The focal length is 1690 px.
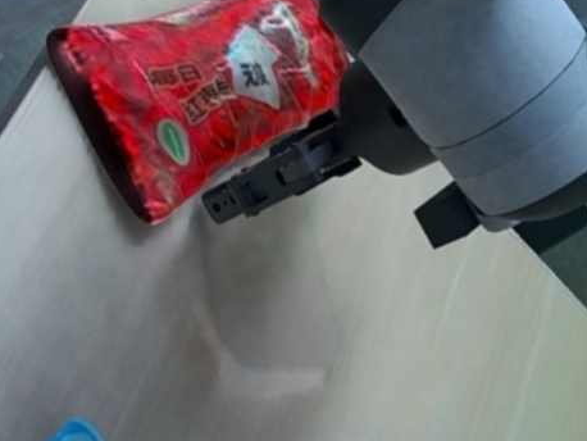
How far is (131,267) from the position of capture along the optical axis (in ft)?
3.255

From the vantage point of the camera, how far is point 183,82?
1030 millimetres

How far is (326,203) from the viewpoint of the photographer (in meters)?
1.137

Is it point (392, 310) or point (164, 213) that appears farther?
point (392, 310)

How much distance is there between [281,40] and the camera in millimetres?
1108

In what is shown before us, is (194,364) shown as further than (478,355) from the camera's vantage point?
No

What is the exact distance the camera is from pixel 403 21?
784mm

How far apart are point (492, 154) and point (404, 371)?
1.168ft

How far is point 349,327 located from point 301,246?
0.204 ft

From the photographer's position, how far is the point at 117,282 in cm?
98.0

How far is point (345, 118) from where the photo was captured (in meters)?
0.973

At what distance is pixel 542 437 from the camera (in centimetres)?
122.4

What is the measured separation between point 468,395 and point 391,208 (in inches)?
5.57

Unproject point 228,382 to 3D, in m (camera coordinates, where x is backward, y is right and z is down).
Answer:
(-1.017, -0.039, 0.098)

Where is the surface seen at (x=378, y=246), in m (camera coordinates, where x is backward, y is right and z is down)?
(-1.162, 0.059, 0.018)

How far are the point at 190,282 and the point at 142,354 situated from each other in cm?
6.6

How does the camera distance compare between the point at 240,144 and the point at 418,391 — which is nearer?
the point at 240,144
